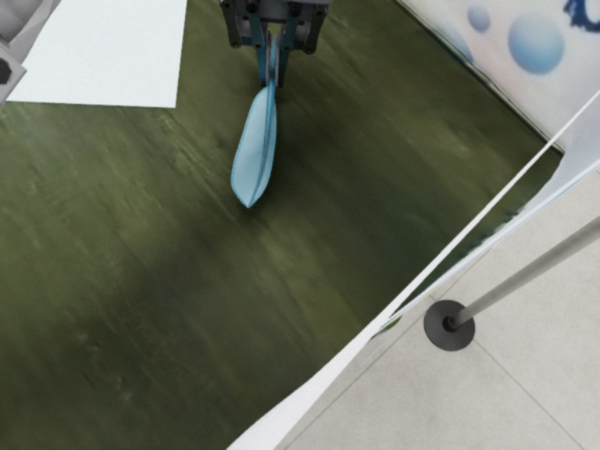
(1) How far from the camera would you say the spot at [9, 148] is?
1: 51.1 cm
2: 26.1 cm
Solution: 1
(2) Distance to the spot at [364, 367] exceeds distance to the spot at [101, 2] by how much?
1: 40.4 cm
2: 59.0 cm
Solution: 2
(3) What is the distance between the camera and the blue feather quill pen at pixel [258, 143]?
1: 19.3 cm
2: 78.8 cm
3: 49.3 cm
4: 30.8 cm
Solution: 3
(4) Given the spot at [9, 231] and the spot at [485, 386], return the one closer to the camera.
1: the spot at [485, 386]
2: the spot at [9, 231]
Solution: 2
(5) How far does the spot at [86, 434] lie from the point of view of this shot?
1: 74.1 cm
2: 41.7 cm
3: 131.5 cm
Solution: 2
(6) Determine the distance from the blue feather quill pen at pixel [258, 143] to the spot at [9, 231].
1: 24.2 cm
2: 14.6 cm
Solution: 1
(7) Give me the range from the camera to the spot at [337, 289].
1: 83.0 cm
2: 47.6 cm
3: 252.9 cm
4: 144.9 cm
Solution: 2
